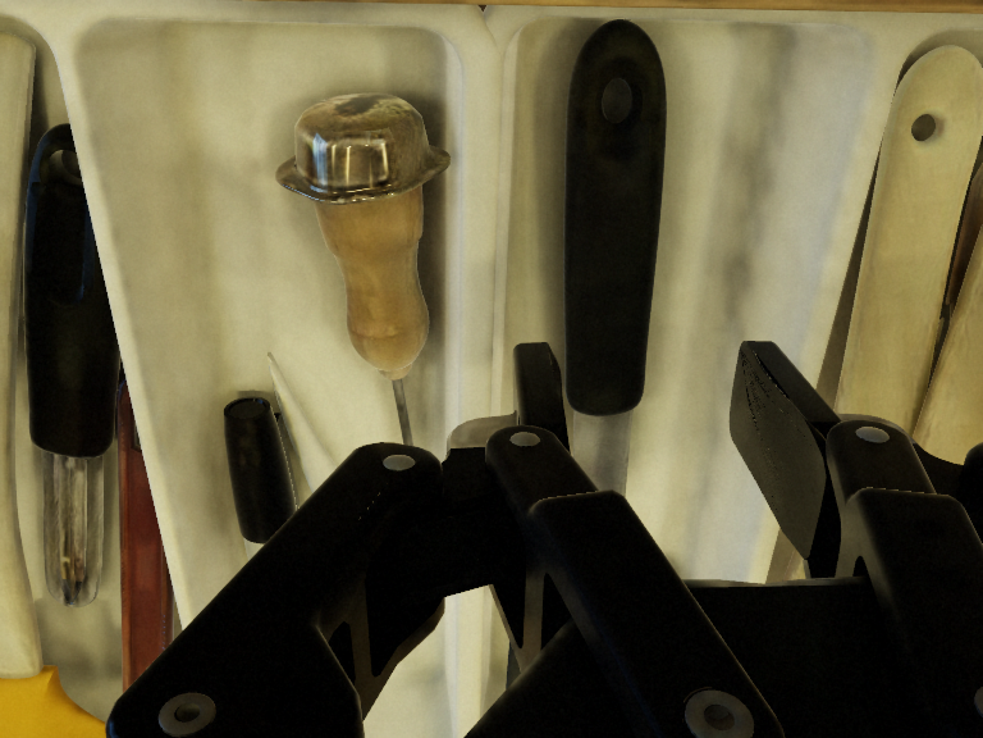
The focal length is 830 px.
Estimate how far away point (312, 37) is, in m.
0.231
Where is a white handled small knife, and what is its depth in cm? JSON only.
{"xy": [310, 452], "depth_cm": 29.2}
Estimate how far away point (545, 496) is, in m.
0.108
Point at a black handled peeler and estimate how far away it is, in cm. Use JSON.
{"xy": [54, 264], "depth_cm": 24.6}
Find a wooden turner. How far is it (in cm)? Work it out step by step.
Location: (905, 203)
Edge pixels: (867, 227), (953, 245)
Apparent size = sqrt((953 - 867)**2 + (245 - 227)**2) = 88 px
True size ~ 2.6 cm
Distance from the camera = focal length * true size / apparent size = 830 * 2.6 / 88 = 24.5 cm
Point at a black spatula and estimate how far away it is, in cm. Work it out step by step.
Location: (625, 228)
Edge pixels: (563, 256), (656, 259)
Apparent size = sqrt((656 - 563)**2 + (259 - 256)**2) = 93 px
True size ~ 2.8 cm
Distance from the camera = focal length * true size / apparent size = 830 * 2.8 / 93 = 25.0 cm
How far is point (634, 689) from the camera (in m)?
0.076
